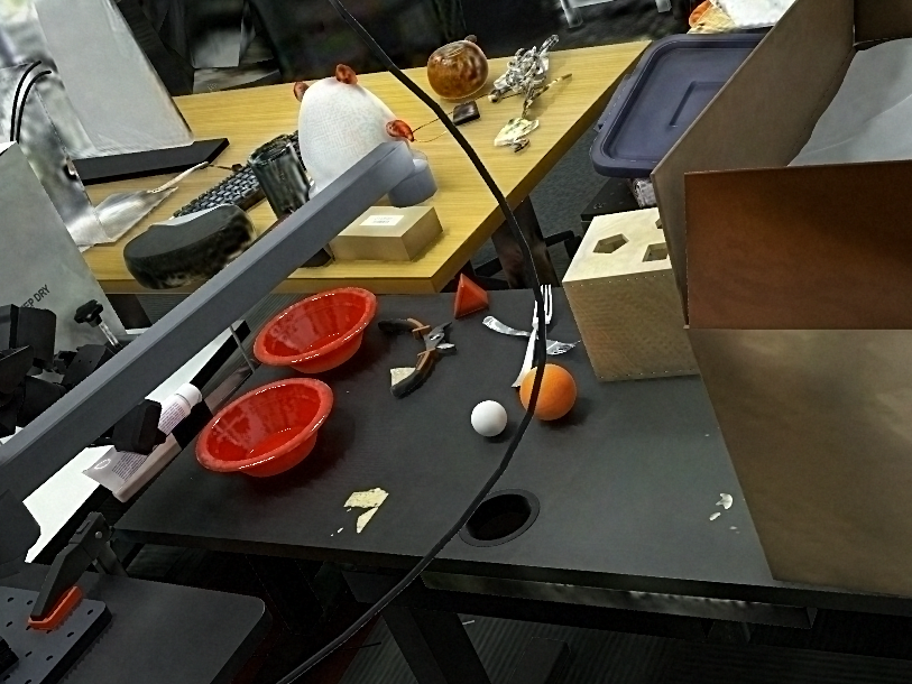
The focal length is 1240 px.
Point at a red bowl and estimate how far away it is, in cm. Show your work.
Position in the image: (307, 334)
Opposite edges: (261, 362), (377, 304)
Size in pixels = √((377 - 261)² + (362 - 304)²) = 130 px
True size ≈ 17.0 cm
Distance from the camera = focal length × true size / size in pixels = 1240 × 17.0 / 130 = 162.2 cm
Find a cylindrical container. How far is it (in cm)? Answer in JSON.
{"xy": [274, 177], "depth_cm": 195.6}
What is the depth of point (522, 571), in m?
1.21
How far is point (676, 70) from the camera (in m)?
1.62
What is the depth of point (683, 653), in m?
2.03
